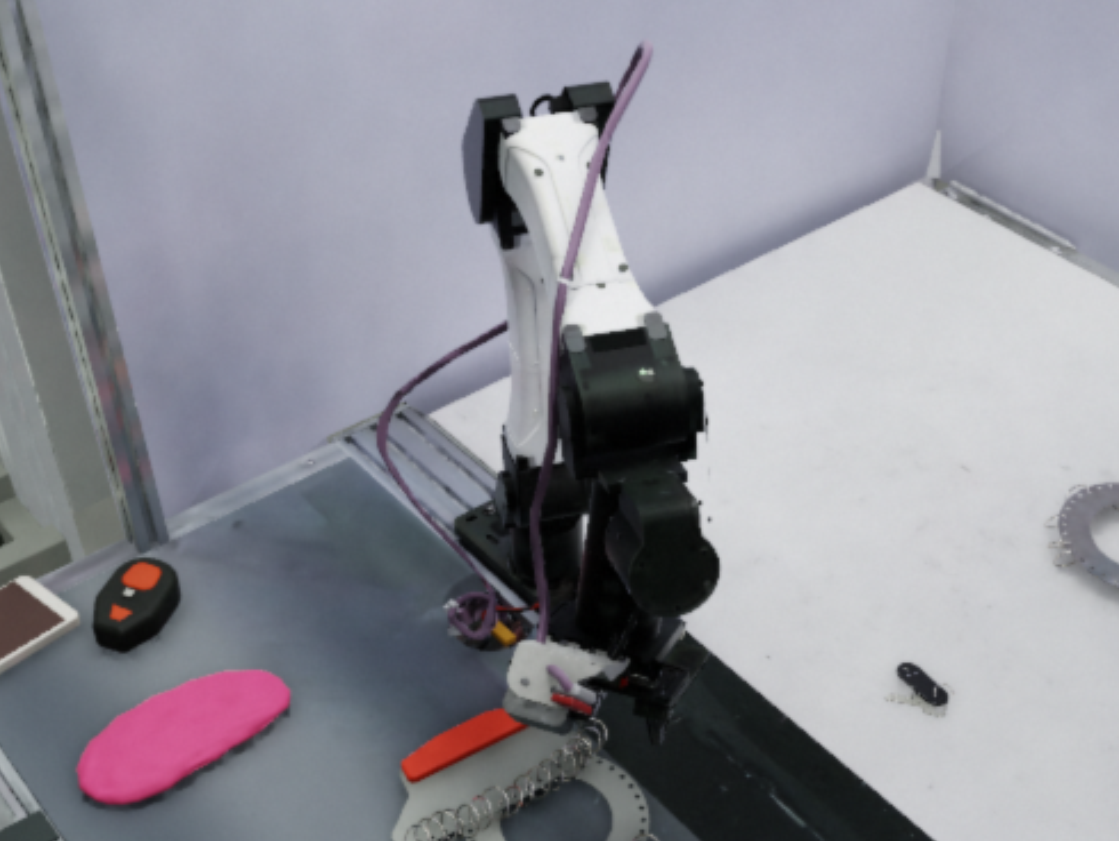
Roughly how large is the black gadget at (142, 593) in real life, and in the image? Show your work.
Actual span ≈ 9.3 cm
Opposite edges: (103, 646), (166, 562)
Apparent span = √((166 - 103)² + (646 - 562)²) = 105 px
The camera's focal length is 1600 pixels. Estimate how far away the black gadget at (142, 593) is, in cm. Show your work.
Distance from the camera = focal length × actual span / apparent span = 1600 × 9.3 / 105 = 141.7 cm
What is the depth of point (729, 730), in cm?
126.5
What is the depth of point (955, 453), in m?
1.51
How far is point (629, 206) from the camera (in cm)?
162.7
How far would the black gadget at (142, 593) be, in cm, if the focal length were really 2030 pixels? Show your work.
Distance from the camera = focal length × actual span / apparent span = 2030 × 9.3 / 105 = 179.8 cm
